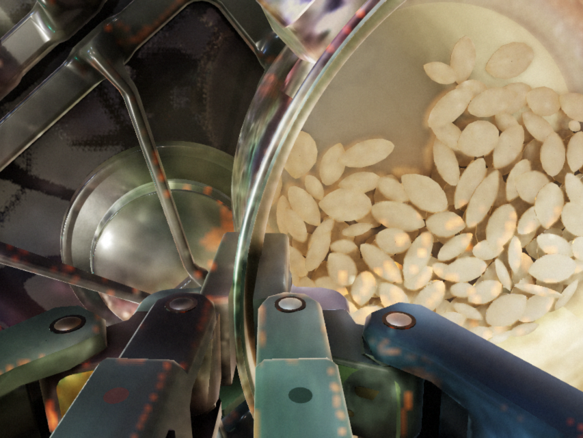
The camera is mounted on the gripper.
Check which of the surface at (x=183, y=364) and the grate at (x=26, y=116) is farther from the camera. The grate at (x=26, y=116)
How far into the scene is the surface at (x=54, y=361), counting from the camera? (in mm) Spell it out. Eighty-four millimetres
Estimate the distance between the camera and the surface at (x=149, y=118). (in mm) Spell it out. Two hundred eighty-one millimetres
